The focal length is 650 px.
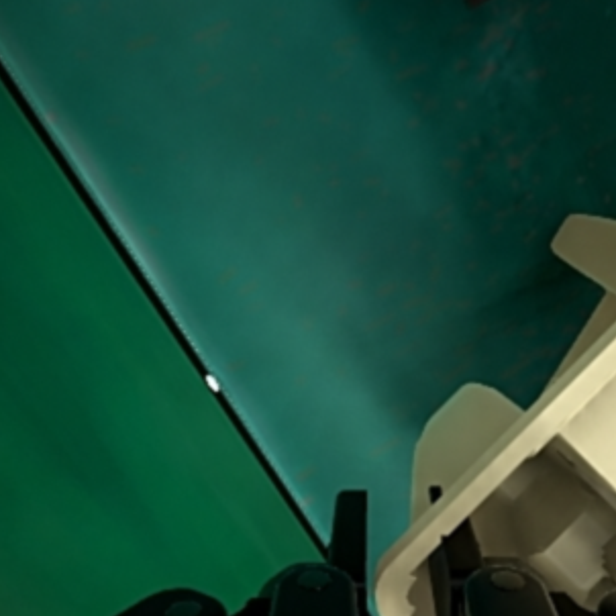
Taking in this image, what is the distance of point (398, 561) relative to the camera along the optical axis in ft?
0.403

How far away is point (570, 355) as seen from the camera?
1.048ft

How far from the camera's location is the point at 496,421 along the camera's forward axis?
14.7cm

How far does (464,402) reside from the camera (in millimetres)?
183

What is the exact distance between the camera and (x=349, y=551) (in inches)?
4.69
